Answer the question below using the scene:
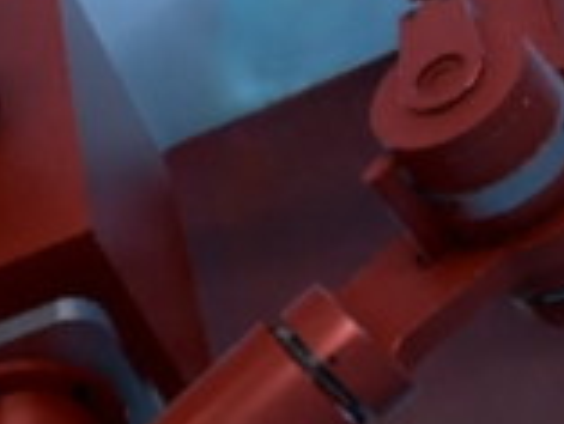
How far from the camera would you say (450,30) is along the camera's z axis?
1.570ft

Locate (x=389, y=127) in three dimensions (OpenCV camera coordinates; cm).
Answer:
(3.9, -3.1, 47.0)

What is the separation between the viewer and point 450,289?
19.08 inches

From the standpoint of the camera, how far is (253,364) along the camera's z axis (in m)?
0.48

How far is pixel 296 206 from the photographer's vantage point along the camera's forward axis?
1.35m

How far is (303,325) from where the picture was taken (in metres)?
0.49

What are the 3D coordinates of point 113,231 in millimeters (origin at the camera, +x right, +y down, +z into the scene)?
(-97, 11, 702)

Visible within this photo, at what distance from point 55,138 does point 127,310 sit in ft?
0.37

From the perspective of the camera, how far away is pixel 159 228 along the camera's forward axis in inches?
33.99

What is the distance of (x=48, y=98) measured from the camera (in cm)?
74.3

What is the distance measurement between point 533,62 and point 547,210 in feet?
0.18

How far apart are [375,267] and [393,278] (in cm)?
1.2

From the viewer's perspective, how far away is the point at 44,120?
0.73m

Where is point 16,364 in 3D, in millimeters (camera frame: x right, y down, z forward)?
(-142, 82, 640)

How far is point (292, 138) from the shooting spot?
4.691 feet
